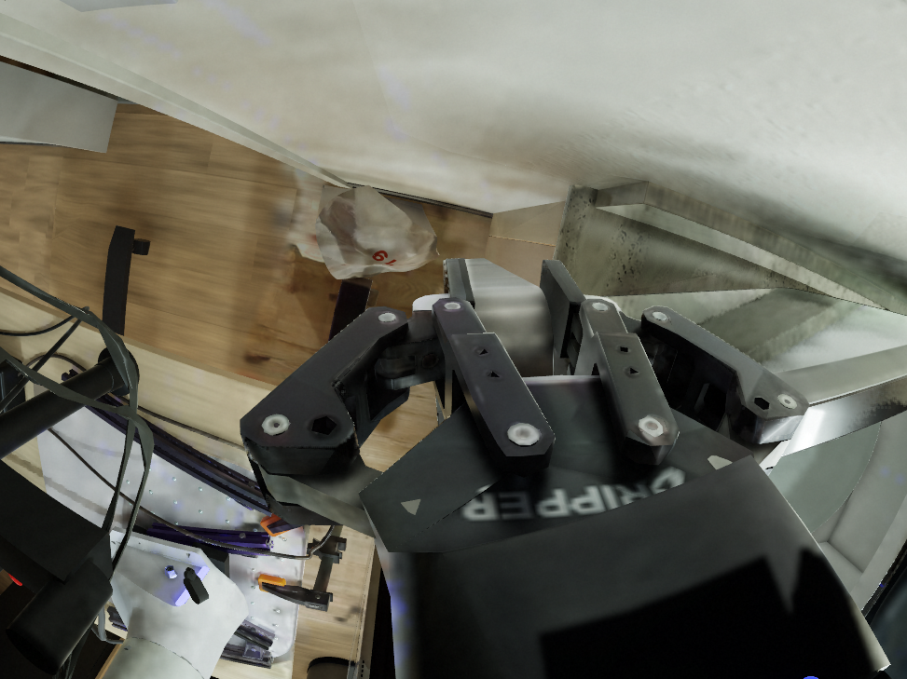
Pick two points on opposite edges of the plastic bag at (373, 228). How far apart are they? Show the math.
Physical span ≈ 26.1 cm
Opposite edges: (316, 233), (430, 225)
Apparent span = sqrt((430 - 316)^2 + (233 - 225)^2) = 114 px
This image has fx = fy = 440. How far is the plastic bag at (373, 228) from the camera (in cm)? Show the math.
Depth = focal length * physical span / apparent span = 440 * 26.1 / 114 = 100.7 cm
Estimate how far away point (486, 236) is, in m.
1.255
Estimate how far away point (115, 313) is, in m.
1.131
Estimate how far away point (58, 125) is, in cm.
86.2
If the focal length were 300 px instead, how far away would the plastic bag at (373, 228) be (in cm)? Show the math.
Depth = focal length * physical span / apparent span = 300 * 26.1 / 114 = 68.7 cm
